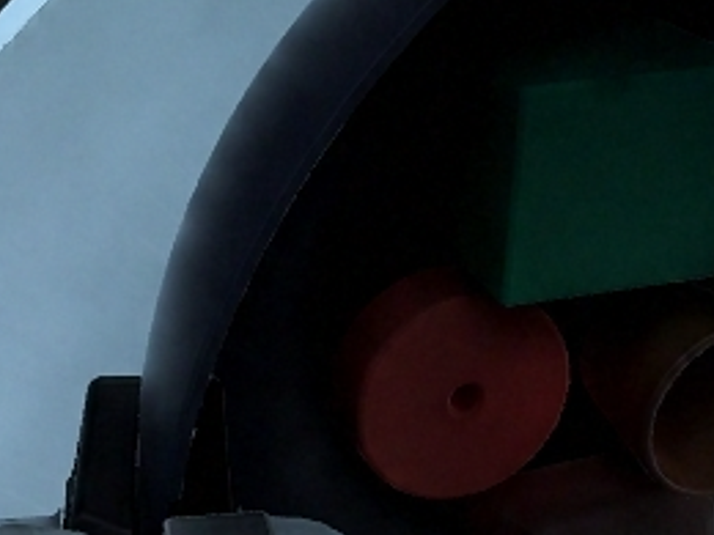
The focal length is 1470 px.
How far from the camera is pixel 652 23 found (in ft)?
0.708

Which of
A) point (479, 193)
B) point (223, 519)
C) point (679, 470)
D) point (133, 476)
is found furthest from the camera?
point (679, 470)

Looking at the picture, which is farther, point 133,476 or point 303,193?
point 303,193

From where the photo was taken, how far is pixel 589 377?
0.778 feet

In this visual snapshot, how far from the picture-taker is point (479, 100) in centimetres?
20.1

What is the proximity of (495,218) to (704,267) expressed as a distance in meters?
0.032

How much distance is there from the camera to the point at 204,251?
5.81 inches

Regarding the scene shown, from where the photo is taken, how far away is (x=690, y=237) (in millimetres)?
208

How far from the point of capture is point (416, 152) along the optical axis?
0.216 meters

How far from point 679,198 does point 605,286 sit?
1.5 centimetres

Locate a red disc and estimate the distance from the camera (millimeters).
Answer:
(487, 366), 220 millimeters

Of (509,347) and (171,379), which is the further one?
(509,347)

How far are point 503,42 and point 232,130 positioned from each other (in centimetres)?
6.0

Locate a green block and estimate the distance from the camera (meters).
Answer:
(638,116), 0.197 meters

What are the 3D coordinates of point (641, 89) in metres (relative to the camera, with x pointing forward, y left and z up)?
(0.196, -0.036, 0.023)

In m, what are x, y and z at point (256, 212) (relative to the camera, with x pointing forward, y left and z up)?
(0.139, 0.009, 0.005)

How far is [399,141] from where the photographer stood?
0.702 ft

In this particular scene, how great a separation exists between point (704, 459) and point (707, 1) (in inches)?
2.75

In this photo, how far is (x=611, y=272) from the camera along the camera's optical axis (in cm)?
20.6
